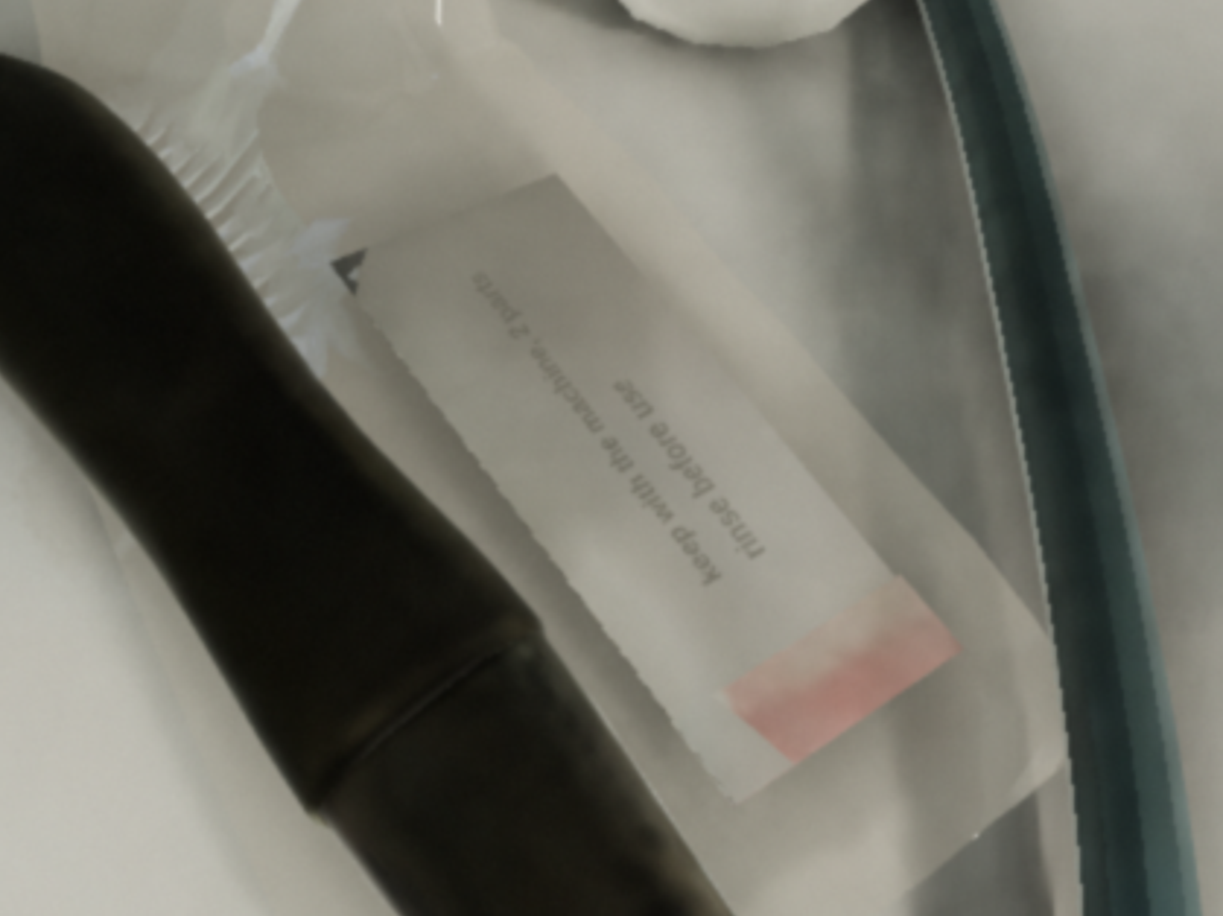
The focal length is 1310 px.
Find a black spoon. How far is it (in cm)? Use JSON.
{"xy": [518, 754], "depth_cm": 8.9}
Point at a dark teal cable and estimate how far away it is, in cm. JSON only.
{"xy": [1136, 829], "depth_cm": 10.3}
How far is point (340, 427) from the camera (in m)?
0.108
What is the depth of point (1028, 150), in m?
0.144
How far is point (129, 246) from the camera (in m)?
0.127
